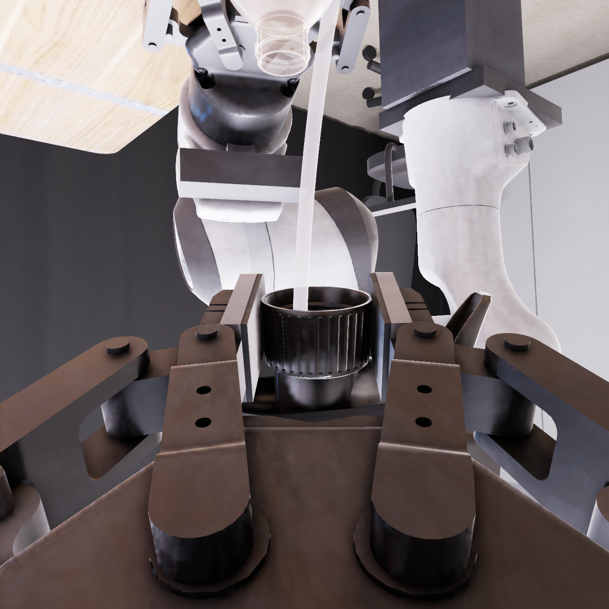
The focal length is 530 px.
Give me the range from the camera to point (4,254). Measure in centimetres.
The distance from the camera to point (4,254) is 180.9 centimeters.

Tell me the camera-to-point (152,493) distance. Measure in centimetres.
Point (152,493) sits 6.4 centimeters from the camera.

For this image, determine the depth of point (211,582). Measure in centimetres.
Seen from the camera, point (211,582) lies at a depth of 6.1 centimeters.

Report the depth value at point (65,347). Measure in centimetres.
The camera sees point (65,347) at a depth of 190.6 centimeters.

